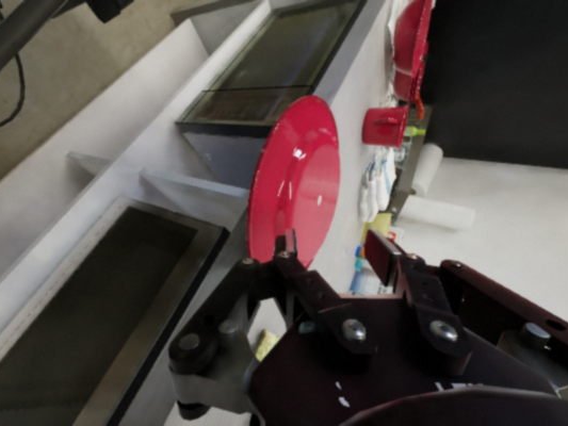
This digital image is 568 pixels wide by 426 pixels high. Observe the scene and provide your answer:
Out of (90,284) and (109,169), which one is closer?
(90,284)

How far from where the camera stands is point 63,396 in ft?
0.922

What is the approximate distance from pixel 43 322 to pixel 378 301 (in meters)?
0.502

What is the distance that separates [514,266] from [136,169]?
4.076 feet

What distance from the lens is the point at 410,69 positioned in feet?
1.799

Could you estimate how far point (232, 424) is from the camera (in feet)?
0.933

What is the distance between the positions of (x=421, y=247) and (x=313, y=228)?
85.8 cm

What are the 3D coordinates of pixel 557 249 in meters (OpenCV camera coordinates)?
(0.981, 0.133, 0.842)

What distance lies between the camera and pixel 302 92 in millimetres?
453

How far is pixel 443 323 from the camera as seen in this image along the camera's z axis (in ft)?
0.228

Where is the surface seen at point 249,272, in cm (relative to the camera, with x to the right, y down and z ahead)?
(-1.6, 2.7, 10.8)

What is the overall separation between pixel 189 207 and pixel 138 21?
33.03 inches

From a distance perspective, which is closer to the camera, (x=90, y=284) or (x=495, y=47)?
(x=90, y=284)

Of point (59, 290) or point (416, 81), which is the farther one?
point (416, 81)

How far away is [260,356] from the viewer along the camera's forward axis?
274 mm

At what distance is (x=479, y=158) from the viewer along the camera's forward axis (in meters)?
1.039

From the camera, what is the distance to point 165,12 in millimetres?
968
